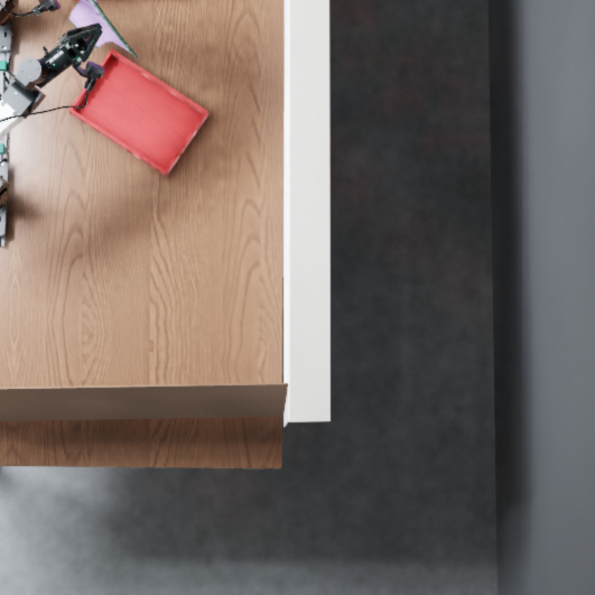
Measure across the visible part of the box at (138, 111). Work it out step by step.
Actual size ≈ 20.9 cm
Edges: (117, 144), (160, 79)
Size in pixels = sqrt((160 - 117)^2 + (144 - 79)^2) = 78 px
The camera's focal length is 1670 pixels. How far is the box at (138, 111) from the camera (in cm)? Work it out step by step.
Distance = focal length * actual size / size in pixels = 1670 * 20.9 / 78 = 447.5 cm
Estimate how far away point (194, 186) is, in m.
4.45
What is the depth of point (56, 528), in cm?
503.5
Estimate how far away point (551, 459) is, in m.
4.18
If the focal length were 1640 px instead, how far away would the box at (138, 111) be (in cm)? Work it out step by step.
Distance = focal length * actual size / size in pixels = 1640 * 20.9 / 78 = 439.4 cm
